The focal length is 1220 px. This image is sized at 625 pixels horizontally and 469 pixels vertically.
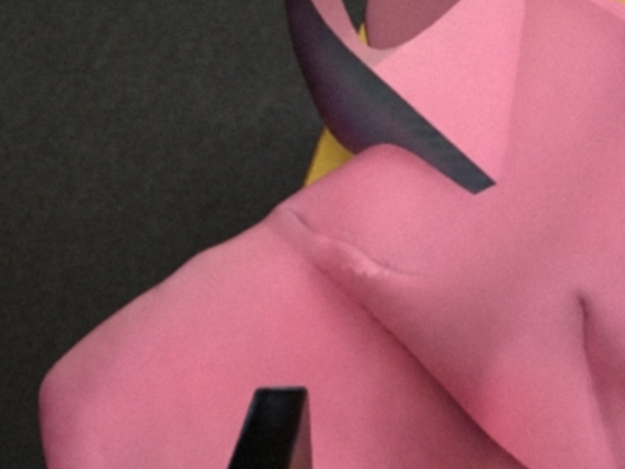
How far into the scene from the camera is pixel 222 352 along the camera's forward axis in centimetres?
27.0

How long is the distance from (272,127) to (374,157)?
93.9 cm

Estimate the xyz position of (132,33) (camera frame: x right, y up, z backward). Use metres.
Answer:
(-0.181, 0.203, -1.256)

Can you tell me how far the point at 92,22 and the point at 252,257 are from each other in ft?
3.411

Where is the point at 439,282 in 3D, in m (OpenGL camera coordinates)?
(0.025, -0.009, -0.238)

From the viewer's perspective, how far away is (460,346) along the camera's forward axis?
0.752ft

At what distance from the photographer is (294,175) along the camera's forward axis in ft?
3.839

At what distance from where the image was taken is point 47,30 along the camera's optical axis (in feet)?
4.157

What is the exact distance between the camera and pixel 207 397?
270mm

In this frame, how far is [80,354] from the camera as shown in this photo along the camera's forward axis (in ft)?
0.889

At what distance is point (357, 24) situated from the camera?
4.054 ft

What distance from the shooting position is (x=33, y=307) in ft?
3.739

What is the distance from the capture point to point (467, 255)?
23.8cm

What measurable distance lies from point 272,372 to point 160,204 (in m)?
0.915

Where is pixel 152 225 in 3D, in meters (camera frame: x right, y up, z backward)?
(-0.149, 0.008, -1.163)
